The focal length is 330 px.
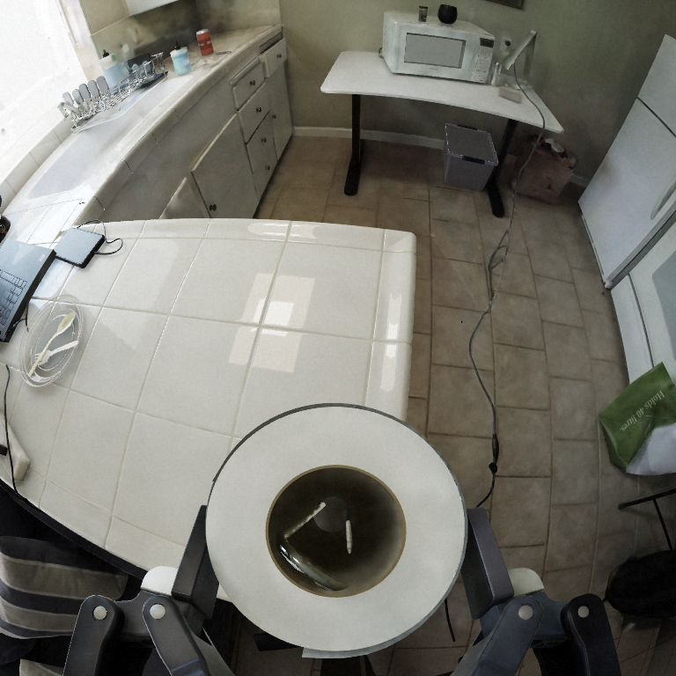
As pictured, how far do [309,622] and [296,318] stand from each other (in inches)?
15.62

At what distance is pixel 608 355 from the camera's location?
4.536 feet

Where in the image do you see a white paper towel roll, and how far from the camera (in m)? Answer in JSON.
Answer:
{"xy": [384, 454], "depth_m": 0.101}

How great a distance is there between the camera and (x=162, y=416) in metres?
0.392

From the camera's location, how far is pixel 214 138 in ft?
3.783

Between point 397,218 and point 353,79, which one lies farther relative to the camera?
point 397,218

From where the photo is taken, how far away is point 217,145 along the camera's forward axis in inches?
46.42

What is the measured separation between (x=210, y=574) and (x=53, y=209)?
1.024 m

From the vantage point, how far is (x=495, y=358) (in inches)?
55.27

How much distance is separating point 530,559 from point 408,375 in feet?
4.185

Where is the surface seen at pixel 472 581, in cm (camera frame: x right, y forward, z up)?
(4.4, 8.2, -8.0)

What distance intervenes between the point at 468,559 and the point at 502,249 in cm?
192.0

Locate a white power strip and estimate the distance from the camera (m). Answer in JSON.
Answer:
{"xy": [22, 465], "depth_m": 0.331}

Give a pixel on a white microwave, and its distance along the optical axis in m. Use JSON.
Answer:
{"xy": [464, 57], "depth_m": 1.160}

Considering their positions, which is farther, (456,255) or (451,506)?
(456,255)

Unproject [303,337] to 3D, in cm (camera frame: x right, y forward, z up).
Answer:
(-4.6, 43.8, 0.1)

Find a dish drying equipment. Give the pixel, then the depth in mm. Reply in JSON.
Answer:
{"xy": [101, 113], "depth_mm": 903}

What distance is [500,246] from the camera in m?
1.696

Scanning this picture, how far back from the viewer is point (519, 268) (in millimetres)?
1629

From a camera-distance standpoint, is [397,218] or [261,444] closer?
[261,444]

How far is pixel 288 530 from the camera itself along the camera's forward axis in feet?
0.366
